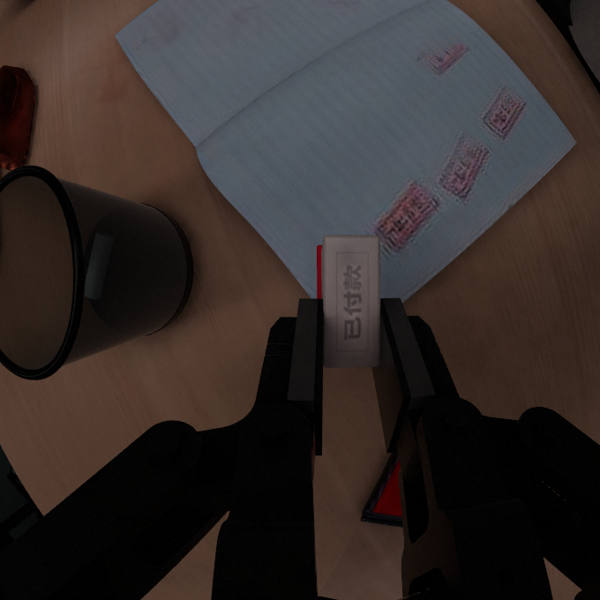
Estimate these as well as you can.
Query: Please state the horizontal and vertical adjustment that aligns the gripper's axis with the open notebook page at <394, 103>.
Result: 3.6 cm right / 6.1 cm up
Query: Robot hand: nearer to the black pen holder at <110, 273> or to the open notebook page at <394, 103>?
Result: black pen holder
